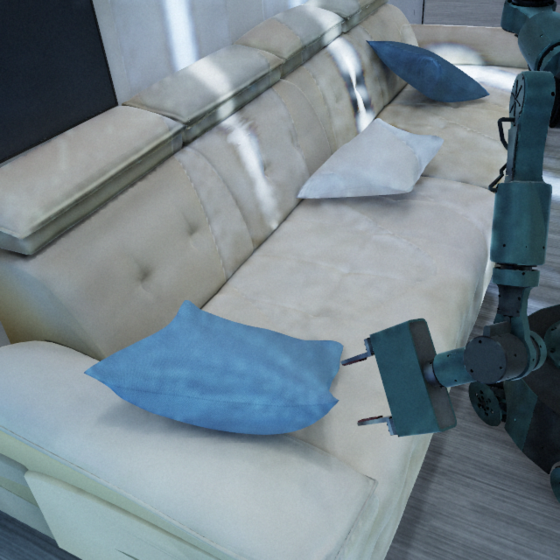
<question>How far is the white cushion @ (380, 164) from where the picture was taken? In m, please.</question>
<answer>1.78 m</answer>
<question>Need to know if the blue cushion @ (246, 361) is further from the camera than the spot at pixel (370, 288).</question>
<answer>no</answer>
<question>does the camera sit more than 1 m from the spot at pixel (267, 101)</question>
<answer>yes</answer>
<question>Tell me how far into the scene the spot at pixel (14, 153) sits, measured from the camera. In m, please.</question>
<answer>1.35 m</answer>
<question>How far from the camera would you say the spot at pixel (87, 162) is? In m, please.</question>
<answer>1.34 m</answer>
